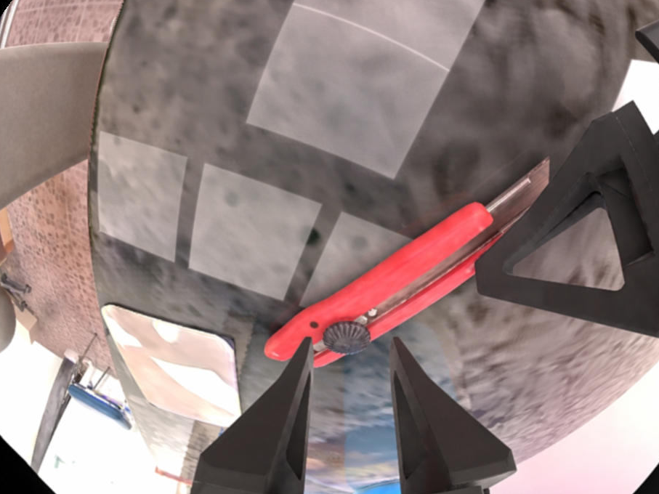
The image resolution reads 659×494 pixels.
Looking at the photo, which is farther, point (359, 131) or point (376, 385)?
point (376, 385)

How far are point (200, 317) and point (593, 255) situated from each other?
235mm

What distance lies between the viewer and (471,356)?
163mm

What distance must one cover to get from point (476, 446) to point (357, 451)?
0.887 ft

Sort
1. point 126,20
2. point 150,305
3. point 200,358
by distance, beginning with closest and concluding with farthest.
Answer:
point 126,20 < point 150,305 < point 200,358

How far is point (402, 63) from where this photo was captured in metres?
0.082

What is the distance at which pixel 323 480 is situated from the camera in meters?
0.351

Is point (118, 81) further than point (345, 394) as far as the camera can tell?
No

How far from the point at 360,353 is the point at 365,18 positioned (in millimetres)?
163

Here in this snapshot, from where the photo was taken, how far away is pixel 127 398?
0.229 metres

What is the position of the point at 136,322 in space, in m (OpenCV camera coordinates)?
(-0.126, 0.048, 0.153)

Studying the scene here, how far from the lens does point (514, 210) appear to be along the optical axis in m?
0.100

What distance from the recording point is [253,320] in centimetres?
14.7

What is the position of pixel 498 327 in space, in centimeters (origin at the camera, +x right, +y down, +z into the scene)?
(10.3, 4.9, 14.9)

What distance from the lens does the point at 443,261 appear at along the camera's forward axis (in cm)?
11.4

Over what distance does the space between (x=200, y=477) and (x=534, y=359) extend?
0.751 feet

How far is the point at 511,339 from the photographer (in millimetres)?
156
